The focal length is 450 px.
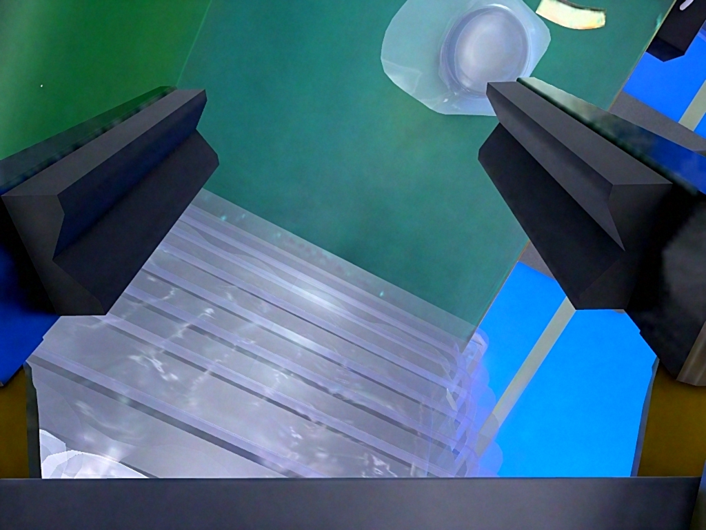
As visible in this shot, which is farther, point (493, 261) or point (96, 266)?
point (493, 261)

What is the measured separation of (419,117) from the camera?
33.5 centimetres

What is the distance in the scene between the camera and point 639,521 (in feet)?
0.070

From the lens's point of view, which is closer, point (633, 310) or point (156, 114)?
point (633, 310)

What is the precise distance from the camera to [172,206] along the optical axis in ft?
0.313

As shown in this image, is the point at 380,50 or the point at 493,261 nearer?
the point at 380,50

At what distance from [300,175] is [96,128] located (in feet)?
0.870

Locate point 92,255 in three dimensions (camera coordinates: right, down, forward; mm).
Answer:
(-41, -1, 71)

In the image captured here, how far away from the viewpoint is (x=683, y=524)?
21mm

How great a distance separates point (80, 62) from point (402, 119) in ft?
0.779

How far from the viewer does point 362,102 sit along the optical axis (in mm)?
333

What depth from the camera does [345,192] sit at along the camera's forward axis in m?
0.347

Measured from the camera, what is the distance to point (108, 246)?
0.246 ft

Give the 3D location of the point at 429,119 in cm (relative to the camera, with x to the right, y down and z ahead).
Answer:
(5.6, -10.8, 33.6)

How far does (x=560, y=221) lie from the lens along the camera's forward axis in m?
0.078

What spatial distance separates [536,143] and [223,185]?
297 millimetres

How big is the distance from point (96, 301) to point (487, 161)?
0.303 feet
